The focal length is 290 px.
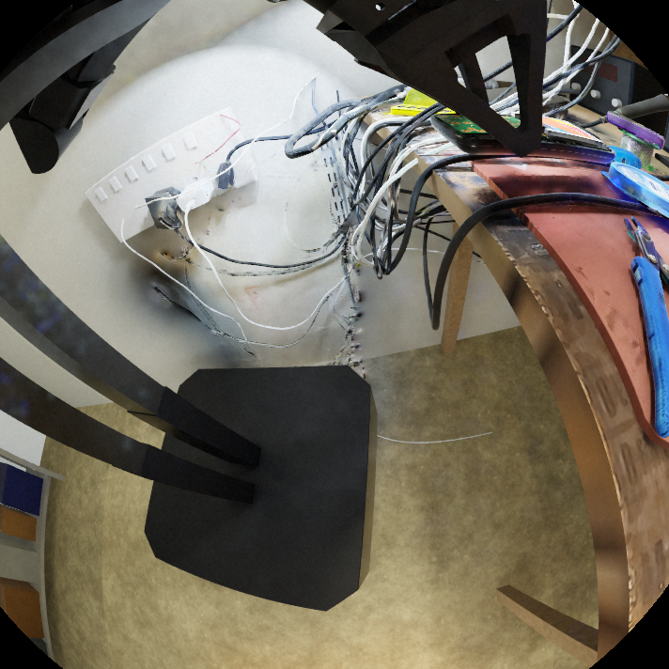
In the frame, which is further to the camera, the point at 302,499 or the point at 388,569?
the point at 388,569

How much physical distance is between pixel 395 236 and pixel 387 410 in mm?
757

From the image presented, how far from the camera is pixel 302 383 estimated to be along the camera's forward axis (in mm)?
746

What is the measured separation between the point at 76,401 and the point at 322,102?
73.14 inches

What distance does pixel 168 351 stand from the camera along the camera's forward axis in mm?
894

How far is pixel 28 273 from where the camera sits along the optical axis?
0.174 metres

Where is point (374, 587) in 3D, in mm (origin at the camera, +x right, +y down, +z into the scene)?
(119, 708, 590)

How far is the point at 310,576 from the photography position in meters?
0.460

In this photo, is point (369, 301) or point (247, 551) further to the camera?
point (369, 301)

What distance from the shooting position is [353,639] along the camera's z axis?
493 mm

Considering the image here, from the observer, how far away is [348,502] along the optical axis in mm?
549

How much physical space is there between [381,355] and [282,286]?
0.476 m

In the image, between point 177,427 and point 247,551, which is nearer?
point 177,427

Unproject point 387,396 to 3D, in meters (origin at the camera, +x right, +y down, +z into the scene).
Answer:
(0.177, 0.204, 0.940)

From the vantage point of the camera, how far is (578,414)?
0.222 feet

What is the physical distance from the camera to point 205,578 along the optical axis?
0.474 m

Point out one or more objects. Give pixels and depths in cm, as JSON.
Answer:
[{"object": "light blue flux tub", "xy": [608, 174], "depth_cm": 11.4}, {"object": "blue handled cutting pliers", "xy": [643, 269], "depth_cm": 6.7}, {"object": "black cable", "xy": [506, 204], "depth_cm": 10.9}, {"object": "black phone", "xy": [568, 139], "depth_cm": 9.6}]

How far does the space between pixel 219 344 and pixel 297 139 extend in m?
0.714
